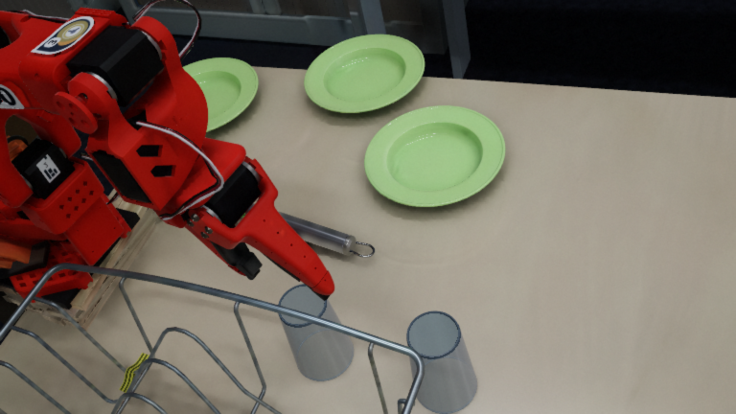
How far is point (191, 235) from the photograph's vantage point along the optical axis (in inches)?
26.48

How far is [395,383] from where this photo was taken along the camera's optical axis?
532 millimetres

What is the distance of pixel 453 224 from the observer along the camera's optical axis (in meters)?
0.621

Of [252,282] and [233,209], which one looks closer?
[233,209]

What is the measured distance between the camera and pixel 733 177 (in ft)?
1.957

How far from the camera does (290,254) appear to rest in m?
0.403

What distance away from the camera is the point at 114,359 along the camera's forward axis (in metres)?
0.573

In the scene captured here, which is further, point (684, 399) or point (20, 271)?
point (20, 271)

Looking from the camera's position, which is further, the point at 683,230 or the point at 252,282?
the point at 252,282

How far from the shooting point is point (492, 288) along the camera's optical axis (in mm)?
570

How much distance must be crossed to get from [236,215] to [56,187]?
204 mm

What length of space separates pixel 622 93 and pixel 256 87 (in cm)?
36.7

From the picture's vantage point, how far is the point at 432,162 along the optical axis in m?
0.670

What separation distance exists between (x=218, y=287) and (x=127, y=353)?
0.290 feet

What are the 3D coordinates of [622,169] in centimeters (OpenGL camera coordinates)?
(21.7, 3.2, -62.5)

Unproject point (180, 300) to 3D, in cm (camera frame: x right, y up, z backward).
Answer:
(-15.9, -7.9, -62.4)

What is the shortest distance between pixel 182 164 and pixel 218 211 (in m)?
0.031
